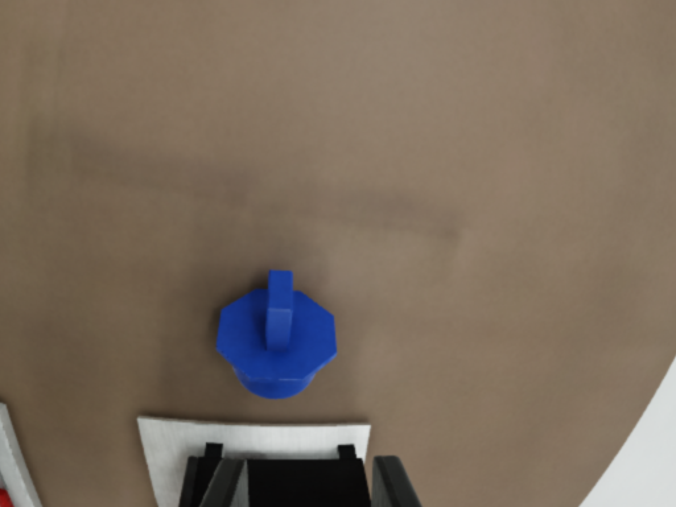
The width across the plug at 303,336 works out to 2.3 in.
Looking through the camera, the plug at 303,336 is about 9.6 in away.
